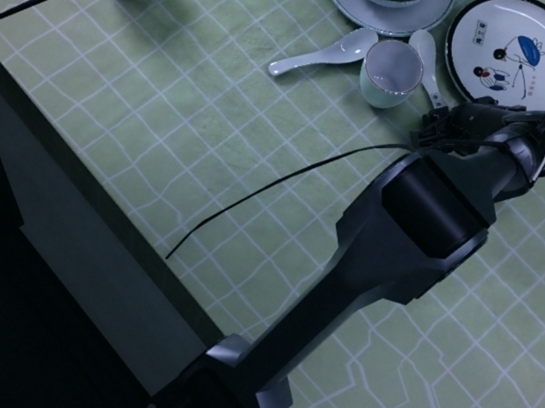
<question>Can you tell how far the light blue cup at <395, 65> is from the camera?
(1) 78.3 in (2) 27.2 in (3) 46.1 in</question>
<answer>3</answer>
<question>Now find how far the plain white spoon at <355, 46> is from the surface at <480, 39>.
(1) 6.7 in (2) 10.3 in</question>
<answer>1</answer>
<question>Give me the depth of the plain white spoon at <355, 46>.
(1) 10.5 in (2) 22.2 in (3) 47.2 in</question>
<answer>3</answer>
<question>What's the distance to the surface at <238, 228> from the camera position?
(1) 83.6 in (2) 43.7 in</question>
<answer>2</answer>
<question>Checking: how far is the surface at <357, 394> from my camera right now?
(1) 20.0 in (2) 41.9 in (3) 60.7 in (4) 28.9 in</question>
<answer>2</answer>
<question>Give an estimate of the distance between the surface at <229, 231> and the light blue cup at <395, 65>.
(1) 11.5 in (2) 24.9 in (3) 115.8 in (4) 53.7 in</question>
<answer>1</answer>
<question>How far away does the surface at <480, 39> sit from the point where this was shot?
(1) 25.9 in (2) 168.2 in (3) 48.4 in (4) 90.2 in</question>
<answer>3</answer>
